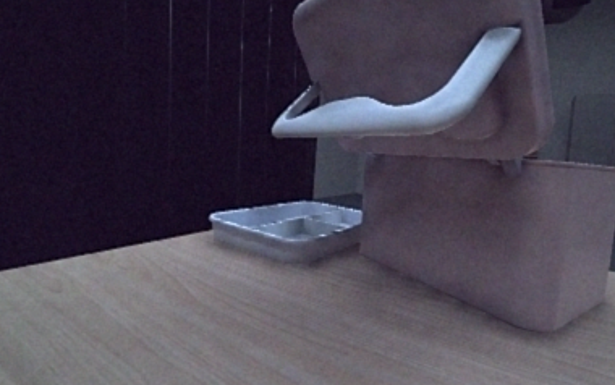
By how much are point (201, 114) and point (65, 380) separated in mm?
1420

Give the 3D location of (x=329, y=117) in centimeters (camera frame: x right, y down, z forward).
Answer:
(1.6, -5.5, 22.5)

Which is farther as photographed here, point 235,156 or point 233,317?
point 235,156

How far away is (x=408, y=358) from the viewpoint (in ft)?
0.633

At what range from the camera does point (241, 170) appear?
1732mm

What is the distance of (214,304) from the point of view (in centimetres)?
25.2

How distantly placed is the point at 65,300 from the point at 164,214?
118.0cm

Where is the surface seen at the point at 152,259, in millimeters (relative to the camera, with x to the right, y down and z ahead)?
(-152, 65, 342)

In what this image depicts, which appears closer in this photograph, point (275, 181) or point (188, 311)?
point (188, 311)

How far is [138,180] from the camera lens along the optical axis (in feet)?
4.184

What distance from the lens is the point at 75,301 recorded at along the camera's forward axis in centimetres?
25.1

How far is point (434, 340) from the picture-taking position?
21.2 cm

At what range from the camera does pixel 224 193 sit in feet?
5.304

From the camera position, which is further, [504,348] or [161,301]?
[161,301]

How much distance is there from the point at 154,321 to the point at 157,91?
125.6 cm

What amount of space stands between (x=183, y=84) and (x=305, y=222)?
1.213m

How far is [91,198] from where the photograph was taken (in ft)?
3.838

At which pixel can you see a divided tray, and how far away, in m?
(282, 240), 0.336 m
